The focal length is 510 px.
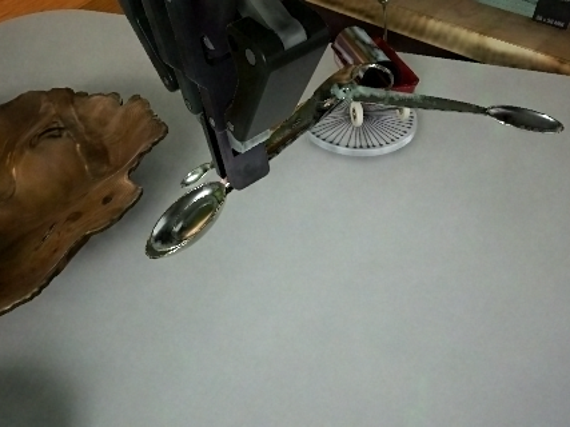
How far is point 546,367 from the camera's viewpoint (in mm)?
290

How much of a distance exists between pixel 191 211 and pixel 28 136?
0.640ft

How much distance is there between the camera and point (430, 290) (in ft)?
1.08

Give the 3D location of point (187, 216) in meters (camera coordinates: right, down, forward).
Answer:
(-0.051, 0.002, 0.267)

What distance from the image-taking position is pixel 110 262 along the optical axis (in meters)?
0.35

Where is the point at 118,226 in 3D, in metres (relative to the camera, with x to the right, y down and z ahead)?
(-0.122, 0.009, 0.373)

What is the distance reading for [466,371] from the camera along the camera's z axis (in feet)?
0.95

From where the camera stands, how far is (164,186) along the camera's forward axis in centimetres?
40.4

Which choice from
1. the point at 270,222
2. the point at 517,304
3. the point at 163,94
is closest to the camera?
the point at 517,304

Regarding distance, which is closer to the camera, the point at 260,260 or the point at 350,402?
the point at 350,402

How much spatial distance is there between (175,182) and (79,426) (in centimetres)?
19.6

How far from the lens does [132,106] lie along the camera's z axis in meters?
0.40

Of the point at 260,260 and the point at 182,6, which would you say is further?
the point at 260,260

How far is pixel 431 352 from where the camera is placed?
29.7 centimetres

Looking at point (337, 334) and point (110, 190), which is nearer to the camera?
point (337, 334)

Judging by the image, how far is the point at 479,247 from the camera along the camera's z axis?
0.35 m

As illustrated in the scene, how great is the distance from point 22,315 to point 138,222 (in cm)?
9.9

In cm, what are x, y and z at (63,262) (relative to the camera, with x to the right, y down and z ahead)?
(-12.1, 2.7, 27.8)

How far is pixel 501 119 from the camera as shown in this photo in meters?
0.27

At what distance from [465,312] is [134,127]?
269 mm

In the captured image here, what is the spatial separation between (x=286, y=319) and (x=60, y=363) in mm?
134

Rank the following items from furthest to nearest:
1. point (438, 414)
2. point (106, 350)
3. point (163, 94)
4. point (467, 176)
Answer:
point (163, 94) > point (467, 176) > point (106, 350) > point (438, 414)

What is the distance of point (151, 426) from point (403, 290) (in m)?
0.17
